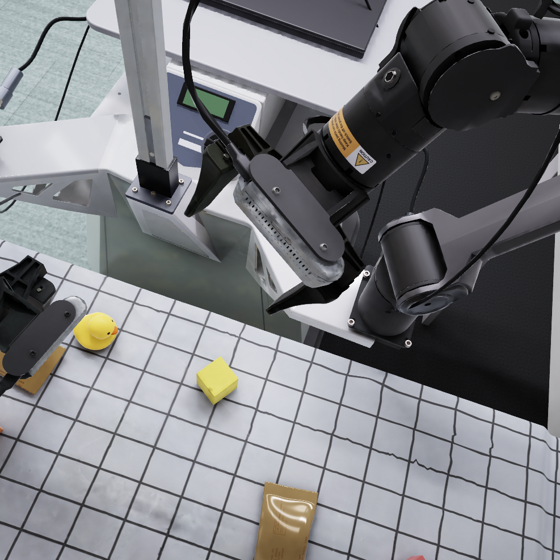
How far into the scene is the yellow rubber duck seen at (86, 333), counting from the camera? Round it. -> ~64 cm.
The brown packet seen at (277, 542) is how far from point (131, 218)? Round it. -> ~61 cm.
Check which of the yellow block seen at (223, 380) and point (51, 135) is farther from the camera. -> Point (51, 135).
